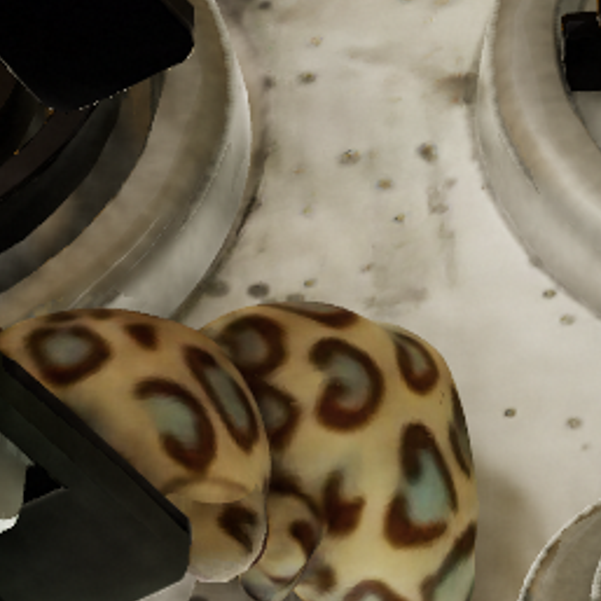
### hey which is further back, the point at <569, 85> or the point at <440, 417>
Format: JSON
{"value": "point at <569, 85>"}

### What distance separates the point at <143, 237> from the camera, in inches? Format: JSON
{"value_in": 19.3}

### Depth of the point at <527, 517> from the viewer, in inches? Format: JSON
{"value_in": 18.2}

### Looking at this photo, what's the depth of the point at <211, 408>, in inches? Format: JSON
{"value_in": 16.5}

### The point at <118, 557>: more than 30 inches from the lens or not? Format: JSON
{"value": false}

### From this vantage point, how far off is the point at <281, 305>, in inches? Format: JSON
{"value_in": 17.4}

